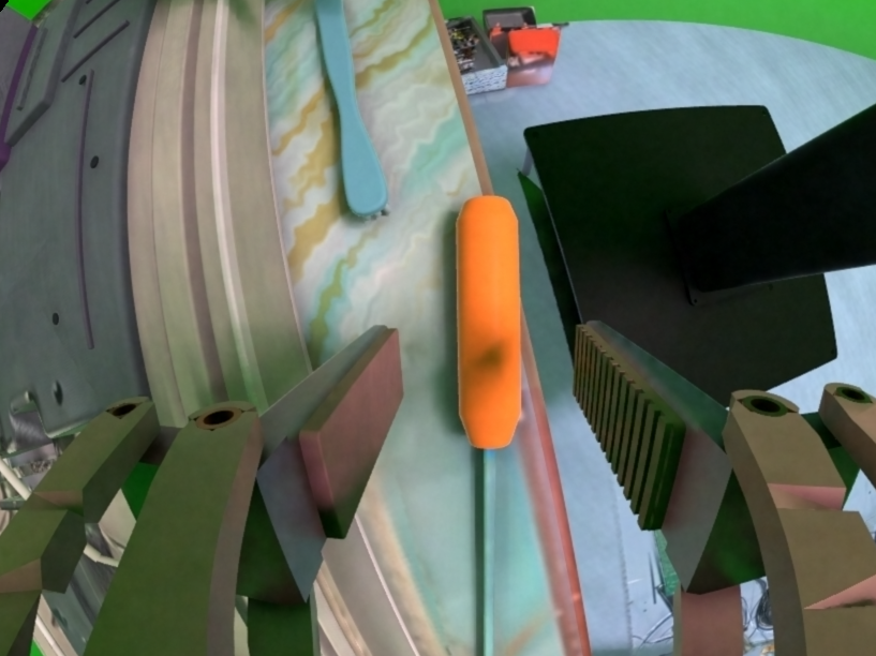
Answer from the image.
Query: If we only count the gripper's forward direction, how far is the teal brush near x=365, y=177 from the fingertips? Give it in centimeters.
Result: 5.2 cm in the pointing direction.
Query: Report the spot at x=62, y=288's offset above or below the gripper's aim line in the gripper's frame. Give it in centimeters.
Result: 2.8 cm up.
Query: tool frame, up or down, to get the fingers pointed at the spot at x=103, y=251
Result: To aim directly at the spot at x=103, y=251, the end effector must shift, in its own frame, up.
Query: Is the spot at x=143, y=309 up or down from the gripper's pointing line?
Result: To aim directly at the spot at x=143, y=309, the end effector must shift, in its own frame, up.
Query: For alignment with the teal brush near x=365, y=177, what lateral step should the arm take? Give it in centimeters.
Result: Approximately 4.6 cm left.
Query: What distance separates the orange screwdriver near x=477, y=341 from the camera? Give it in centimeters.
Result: 13.9 cm.
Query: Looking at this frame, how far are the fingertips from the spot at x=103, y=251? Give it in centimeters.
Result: That's about 16.4 cm.
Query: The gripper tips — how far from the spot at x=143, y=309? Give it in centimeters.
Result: The fingertips are 13.6 cm from the spot at x=143, y=309.
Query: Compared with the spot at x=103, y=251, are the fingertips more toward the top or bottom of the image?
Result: The fingertips are nearer the bottom of the image than the spot at x=103, y=251.
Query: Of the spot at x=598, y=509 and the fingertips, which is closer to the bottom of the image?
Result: The spot at x=598, y=509 is closer to the bottom edge than the fingertips.
